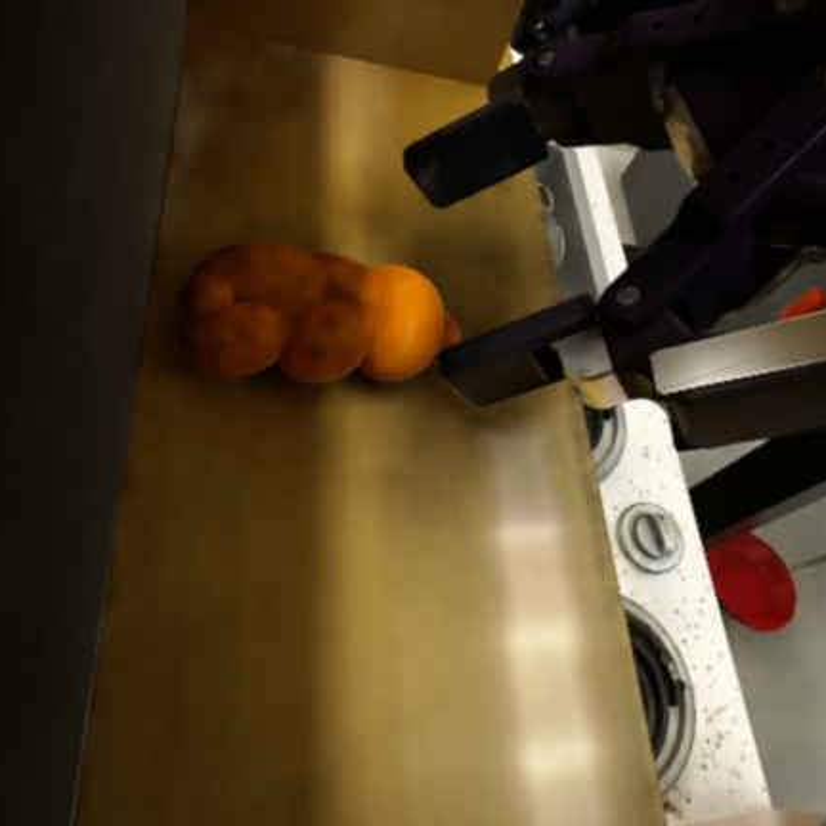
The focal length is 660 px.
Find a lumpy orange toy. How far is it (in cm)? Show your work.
Location: (278, 310)
Edge pixels: (179, 304), (456, 323)
Apparent size = √((456 - 179)² + (323 - 304)²) = 278 px
Physical size ≈ 7.7 cm
Depth = focal length × physical size / apparent size = 660 × 7.7 / 278 = 18.3 cm
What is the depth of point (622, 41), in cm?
15.3
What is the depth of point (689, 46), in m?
0.146
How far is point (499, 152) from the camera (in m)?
0.182
